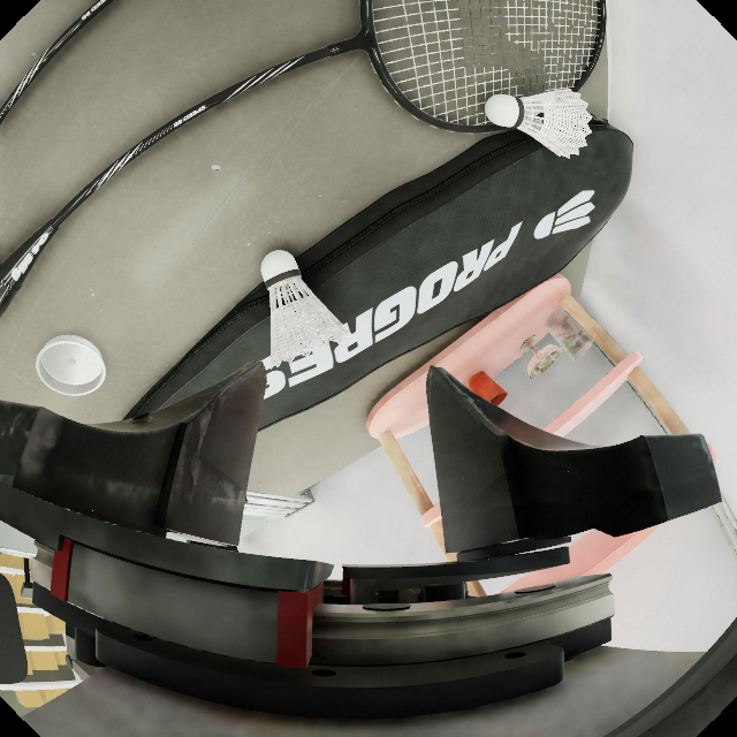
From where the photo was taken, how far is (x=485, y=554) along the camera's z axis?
8.8 cm

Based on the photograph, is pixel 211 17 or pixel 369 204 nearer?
pixel 211 17

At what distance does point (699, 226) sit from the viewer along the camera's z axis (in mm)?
244

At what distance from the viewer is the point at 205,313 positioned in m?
0.252

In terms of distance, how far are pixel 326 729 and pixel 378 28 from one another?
0.271 meters

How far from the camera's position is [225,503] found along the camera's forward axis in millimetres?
101

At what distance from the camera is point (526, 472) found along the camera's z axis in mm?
69

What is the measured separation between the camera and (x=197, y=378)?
28.3 centimetres

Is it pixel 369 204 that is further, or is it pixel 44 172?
pixel 369 204

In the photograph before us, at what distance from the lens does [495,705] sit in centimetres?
1.9

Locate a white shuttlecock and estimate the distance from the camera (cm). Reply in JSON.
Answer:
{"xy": [274, 264], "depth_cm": 22.6}

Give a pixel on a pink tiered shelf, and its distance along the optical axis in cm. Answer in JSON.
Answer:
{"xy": [503, 335], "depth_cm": 48.0}

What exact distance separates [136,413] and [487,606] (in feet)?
1.108

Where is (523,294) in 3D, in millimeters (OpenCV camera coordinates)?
(211, -101, 423)

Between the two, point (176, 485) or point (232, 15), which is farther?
point (232, 15)

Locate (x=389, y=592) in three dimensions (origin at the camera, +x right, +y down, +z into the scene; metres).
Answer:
(0.007, 0.069, 0.089)

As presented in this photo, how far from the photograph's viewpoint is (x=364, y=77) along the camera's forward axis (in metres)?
0.163

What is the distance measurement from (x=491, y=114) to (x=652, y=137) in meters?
0.255

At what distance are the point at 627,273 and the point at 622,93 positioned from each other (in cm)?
30.2
